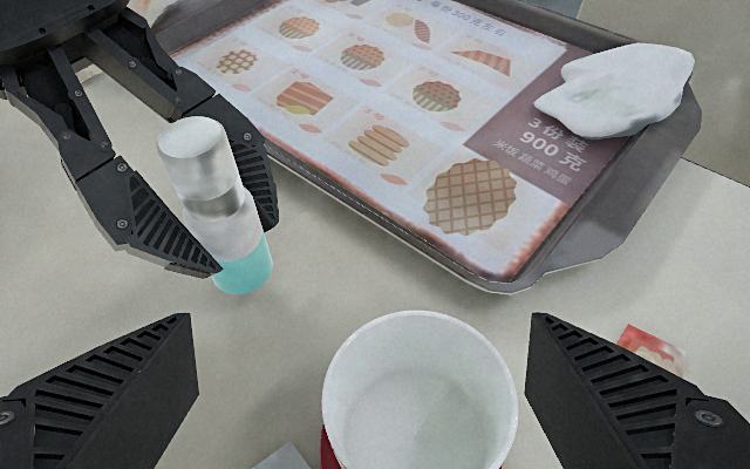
The photo places the dark gray serving tray at (643, 168) at a depth of 0.347 m.
I can touch the white crumpled napkin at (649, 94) with my fingertips by moving 0.200 m to the right, 0.067 m up and 0.226 m forward.
The lateral correction needed for the dark gray serving tray at (643, 168) is to the right.
